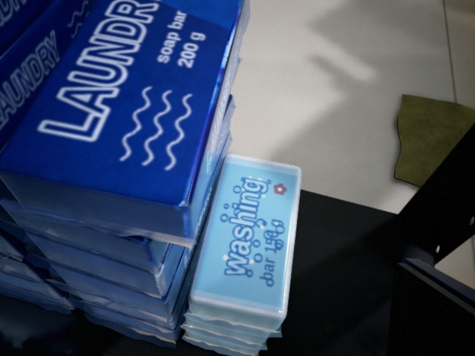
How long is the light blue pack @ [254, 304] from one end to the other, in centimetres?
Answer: Roughly 10.1 centimetres at its longest.
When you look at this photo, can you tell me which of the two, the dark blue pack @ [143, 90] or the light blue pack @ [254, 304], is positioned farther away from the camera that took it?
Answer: That would be the light blue pack.
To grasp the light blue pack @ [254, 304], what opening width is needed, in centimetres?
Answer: Around 5.0 centimetres, I'd say.
